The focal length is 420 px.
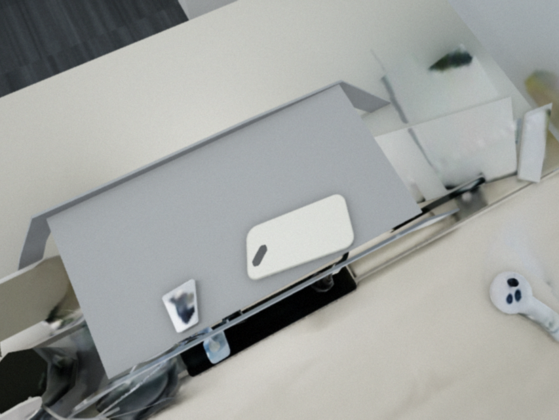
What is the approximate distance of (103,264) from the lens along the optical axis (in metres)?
0.52

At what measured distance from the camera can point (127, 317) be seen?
50.2 centimetres

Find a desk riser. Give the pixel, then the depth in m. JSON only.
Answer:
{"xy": [254, 180], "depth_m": 0.559}

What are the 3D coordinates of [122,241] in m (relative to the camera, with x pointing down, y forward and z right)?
(0.040, 0.528, -0.198)

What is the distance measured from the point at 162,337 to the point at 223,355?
13.4 centimetres

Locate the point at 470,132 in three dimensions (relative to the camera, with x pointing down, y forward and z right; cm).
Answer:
(-13.9, 76.9, 34.4)

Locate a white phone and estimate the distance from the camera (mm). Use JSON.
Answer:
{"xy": [314, 237], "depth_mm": 528}

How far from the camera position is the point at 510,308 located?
2.138ft

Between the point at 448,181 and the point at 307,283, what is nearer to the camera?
the point at 307,283

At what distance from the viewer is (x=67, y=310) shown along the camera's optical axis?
58.8 centimetres

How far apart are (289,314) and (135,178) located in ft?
0.99

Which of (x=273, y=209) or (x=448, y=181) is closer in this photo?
(x=273, y=209)

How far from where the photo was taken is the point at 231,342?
2.078 ft

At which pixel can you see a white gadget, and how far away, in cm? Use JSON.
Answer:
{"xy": [519, 299], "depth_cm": 65.2}

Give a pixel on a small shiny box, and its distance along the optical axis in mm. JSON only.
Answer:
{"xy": [177, 307], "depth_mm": 492}

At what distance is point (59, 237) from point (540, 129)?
2.653ft

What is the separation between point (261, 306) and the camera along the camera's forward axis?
1.638 feet

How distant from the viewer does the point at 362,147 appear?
1.899 feet

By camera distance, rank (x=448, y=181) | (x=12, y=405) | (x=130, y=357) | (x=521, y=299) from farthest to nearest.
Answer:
(x=448, y=181)
(x=521, y=299)
(x=12, y=405)
(x=130, y=357)

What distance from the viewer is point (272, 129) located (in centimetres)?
58.2

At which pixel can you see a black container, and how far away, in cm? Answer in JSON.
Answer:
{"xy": [34, 364], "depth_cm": 54.3}

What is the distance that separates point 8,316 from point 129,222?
23.0 centimetres
